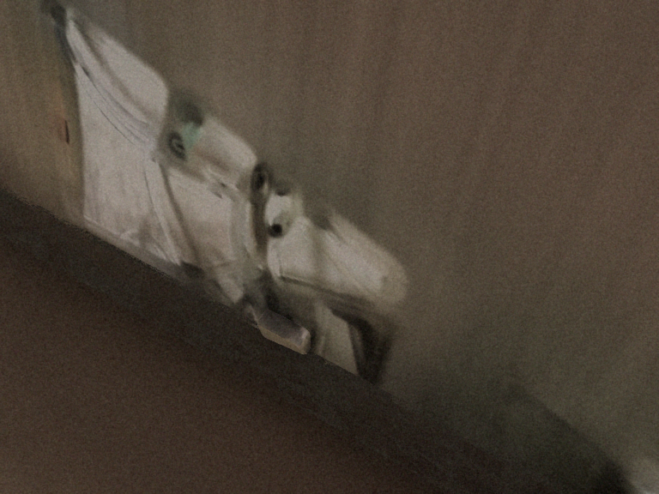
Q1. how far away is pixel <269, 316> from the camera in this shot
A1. Estimated at 0.323 m.

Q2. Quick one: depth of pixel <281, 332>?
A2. The camera is 0.316 m from pixel <281, 332>.

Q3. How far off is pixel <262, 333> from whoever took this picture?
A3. It's about 0.329 m away.

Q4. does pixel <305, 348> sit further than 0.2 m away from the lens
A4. Yes

